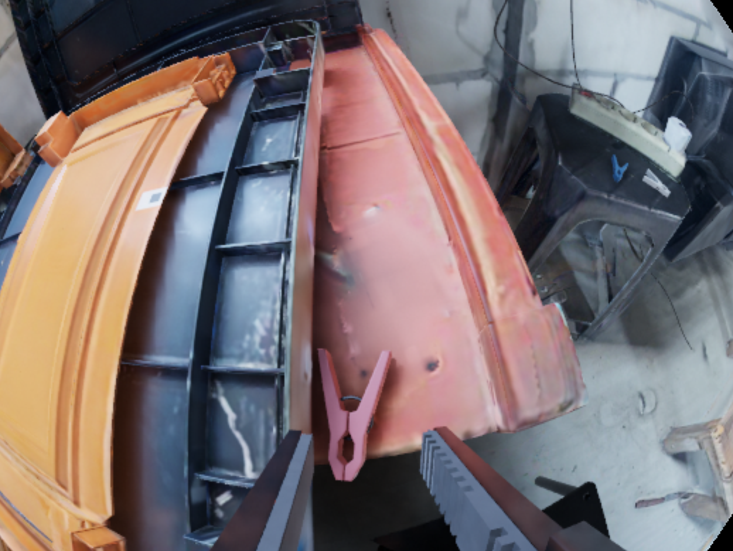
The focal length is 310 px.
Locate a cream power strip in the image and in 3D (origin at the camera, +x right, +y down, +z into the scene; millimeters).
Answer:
(644, 140), at (464, -217, 342)

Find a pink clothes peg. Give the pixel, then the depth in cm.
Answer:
(337, 410), 11.2 cm

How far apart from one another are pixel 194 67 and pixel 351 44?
16.6cm

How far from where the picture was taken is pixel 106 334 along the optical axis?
0.382 ft

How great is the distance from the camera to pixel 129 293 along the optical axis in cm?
12.5

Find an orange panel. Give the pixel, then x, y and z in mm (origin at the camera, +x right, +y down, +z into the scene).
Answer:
(150, 123), at (-165, -118, 183)

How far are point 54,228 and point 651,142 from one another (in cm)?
75.8

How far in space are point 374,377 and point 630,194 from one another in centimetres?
47.3

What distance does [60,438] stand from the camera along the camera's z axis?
8.9 centimetres

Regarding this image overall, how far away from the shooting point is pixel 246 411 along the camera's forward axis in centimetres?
11.6

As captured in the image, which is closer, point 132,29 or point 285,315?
point 285,315

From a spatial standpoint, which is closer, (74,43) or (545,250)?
(74,43)

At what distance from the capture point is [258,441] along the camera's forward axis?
0.111 meters

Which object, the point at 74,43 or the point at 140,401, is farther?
the point at 74,43

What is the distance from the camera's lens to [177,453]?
10.8 centimetres

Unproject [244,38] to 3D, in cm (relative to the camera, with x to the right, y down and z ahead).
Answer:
(-11.2, -22.5, 22.3)

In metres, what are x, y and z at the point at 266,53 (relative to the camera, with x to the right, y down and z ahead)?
(-0.081, -0.187, 0.208)

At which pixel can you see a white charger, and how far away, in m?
(677,146), 0.297 m

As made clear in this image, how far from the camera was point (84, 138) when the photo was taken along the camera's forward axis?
21.2cm

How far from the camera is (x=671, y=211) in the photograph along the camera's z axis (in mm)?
313

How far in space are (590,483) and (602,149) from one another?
499mm
